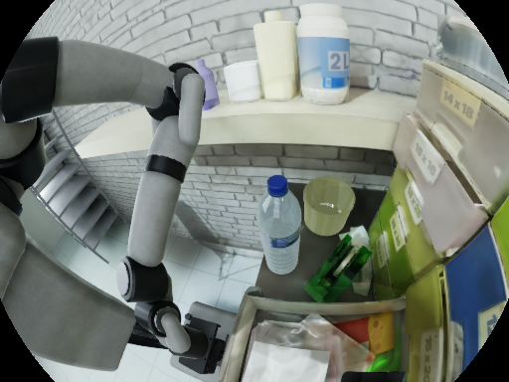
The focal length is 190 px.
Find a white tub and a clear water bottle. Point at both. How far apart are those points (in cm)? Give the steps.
White tub: at (241, 90), depth ≈ 41.9 cm
Clear water bottle: at (284, 218), depth ≈ 31.5 cm
Gap in the image plane ≈ 30.4 cm
Depth gap = 41.9 - 31.5 = 10.4 cm
Total distance = √(gap in the image plane² + depth gap²) = √(30.4² + 10.4²) = 32.1 cm
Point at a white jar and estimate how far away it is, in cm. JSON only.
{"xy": [330, 49], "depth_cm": 27.8}
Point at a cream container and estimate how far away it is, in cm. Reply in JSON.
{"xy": [278, 63], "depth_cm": 35.0}
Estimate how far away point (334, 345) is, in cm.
23.0
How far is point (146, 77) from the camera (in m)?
0.178
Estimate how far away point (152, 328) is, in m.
0.177
